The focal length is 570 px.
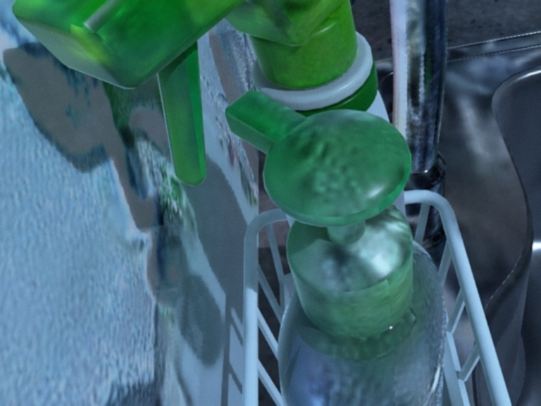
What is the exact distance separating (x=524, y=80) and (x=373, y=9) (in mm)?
160

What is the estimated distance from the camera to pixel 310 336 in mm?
147

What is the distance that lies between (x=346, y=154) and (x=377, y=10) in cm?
45.9

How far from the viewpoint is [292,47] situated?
5.92 inches

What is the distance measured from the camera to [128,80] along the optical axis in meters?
0.108

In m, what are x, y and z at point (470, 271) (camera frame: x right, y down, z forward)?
(0.085, 0.029, 0.242)

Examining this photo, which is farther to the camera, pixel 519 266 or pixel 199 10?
pixel 519 266

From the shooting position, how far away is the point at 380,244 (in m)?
0.127

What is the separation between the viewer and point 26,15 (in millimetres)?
105

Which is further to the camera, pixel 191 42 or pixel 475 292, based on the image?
pixel 475 292

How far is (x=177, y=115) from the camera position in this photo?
13.3 cm

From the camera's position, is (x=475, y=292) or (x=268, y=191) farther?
(x=475, y=292)

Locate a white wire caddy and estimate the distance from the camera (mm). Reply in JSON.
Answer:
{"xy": [482, 348], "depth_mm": 219}

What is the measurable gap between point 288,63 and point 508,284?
23.7 centimetres

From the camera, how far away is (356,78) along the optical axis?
0.162 m

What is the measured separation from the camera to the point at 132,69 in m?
0.107

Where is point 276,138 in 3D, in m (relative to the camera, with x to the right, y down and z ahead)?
(0.001, -0.013, 0.118)

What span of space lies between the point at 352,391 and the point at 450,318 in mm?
141
